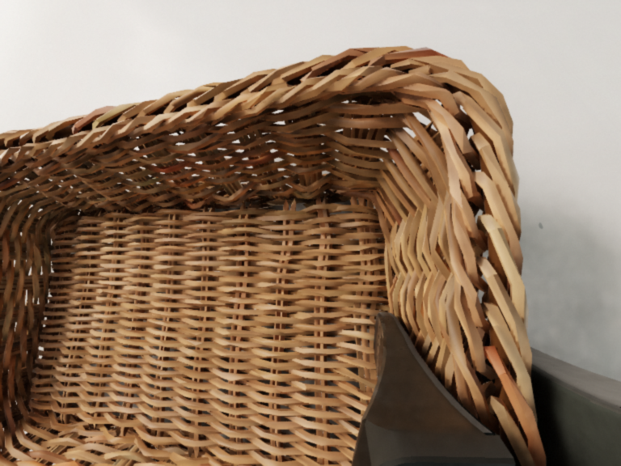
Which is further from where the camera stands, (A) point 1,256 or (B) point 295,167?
(A) point 1,256

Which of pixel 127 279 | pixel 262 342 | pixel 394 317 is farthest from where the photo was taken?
pixel 127 279

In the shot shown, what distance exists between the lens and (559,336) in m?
0.114

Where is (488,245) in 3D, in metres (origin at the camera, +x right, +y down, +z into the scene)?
(0.046, 0.003, 0.068)

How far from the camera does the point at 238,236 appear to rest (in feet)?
0.482

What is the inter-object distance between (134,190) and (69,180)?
38 mm

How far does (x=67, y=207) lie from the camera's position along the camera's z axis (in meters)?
0.188

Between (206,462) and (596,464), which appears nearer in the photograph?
(596,464)

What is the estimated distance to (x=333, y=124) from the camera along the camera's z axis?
0.325ft

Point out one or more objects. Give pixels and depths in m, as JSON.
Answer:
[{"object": "brown wicker basket", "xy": [444, 267], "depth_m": 0.082}]

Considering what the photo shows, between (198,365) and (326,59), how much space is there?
15.5 cm

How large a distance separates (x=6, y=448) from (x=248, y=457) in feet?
0.486

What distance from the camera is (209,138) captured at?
0.377ft

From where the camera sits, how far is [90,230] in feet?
0.590

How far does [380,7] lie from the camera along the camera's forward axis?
15.9 centimetres

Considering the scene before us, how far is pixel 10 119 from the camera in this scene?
0.255 metres

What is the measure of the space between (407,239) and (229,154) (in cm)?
9.0

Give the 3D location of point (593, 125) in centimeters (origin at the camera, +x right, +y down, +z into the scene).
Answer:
(12.9, -4.9, 12.0)
